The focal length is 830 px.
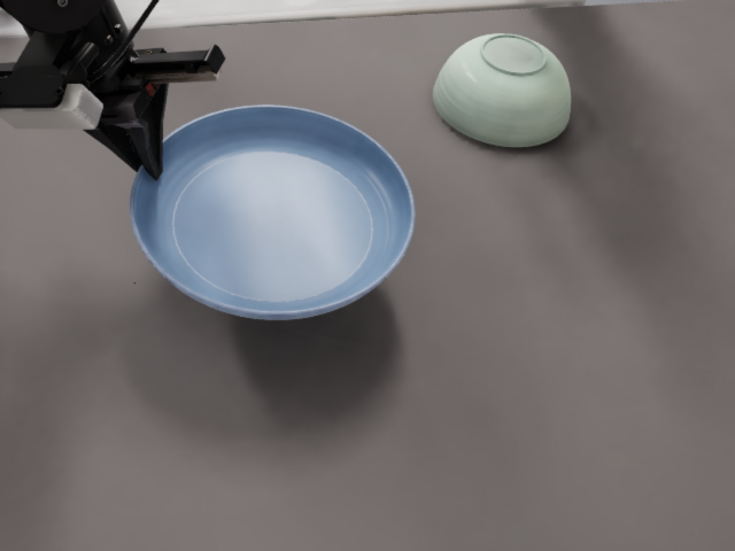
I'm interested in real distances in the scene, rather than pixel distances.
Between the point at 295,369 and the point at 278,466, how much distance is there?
77 millimetres

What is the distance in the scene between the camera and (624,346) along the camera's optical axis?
0.632 m

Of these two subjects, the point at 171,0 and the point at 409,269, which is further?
the point at 171,0

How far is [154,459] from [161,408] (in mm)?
39

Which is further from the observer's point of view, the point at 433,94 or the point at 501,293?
the point at 433,94

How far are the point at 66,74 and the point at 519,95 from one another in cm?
42.6

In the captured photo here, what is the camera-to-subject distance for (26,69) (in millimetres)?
459

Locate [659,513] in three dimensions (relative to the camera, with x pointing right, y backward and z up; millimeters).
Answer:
(191, -544, -156)

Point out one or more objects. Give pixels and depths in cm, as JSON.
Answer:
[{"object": "green bowl", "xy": [520, 96], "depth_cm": 74.8}, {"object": "blue plate", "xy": [231, 241], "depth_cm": 58.3}]

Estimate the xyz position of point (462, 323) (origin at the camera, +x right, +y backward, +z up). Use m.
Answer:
(0.072, -0.632, -0.036)

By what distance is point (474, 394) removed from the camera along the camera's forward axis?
59.1 cm

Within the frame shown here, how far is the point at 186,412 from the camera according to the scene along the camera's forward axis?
1.841 ft

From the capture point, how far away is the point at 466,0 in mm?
926

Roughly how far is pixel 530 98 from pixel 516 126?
0.028 meters

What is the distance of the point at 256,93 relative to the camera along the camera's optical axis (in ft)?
2.590

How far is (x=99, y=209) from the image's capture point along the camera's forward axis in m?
0.674

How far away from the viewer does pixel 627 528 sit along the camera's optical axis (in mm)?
535

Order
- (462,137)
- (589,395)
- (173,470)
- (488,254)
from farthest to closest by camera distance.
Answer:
(462,137) → (488,254) → (589,395) → (173,470)
